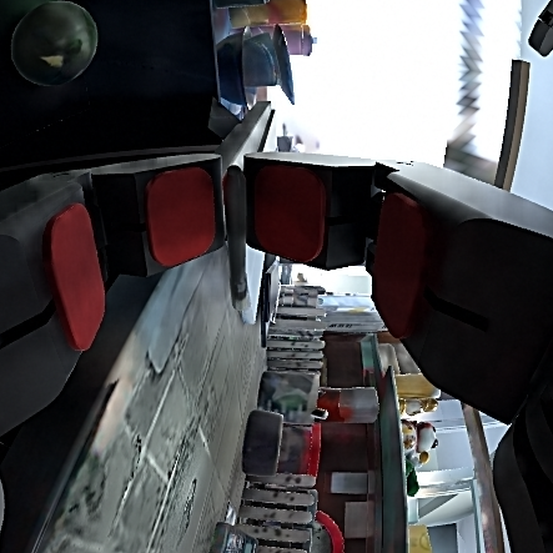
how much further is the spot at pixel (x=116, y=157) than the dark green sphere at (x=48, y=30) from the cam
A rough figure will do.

11 inches

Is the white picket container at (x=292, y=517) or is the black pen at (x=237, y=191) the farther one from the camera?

The white picket container

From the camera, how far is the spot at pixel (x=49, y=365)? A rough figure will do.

2 inches

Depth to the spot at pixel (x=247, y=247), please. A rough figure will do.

11 inches

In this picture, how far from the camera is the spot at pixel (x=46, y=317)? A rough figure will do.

2 inches

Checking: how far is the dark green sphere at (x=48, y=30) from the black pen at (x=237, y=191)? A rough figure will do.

17 inches

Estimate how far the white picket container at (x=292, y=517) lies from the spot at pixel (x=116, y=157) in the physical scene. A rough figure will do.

27 inches

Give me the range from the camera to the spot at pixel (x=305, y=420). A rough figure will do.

21 inches

